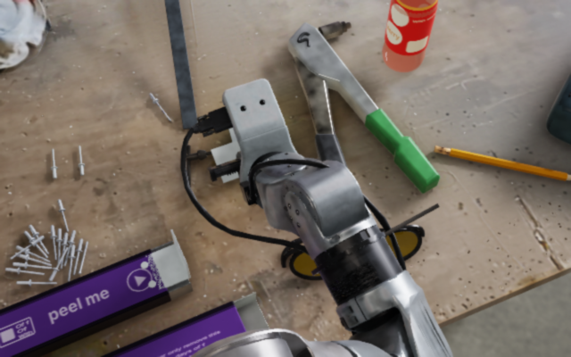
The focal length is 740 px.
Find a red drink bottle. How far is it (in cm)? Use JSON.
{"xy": [402, 57], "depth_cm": 88.2}
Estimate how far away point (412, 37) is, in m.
0.847
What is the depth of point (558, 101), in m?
0.830
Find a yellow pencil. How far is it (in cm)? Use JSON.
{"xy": [475, 157], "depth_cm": 83.9}
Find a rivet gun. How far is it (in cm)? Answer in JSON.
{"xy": [311, 57], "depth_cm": 89.3}
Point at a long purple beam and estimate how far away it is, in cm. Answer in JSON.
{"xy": [143, 281], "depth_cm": 74.3}
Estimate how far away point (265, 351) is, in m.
0.401
